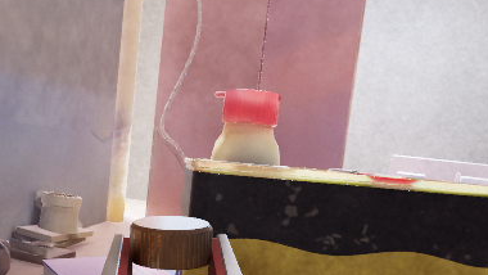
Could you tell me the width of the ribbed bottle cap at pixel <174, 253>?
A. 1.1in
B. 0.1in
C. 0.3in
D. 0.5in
A

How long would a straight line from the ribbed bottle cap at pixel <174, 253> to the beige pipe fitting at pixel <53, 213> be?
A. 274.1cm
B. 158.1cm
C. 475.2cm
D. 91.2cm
D

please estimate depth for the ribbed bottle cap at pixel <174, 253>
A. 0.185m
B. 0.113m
A

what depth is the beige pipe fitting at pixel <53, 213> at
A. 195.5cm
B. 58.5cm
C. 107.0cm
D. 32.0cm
C

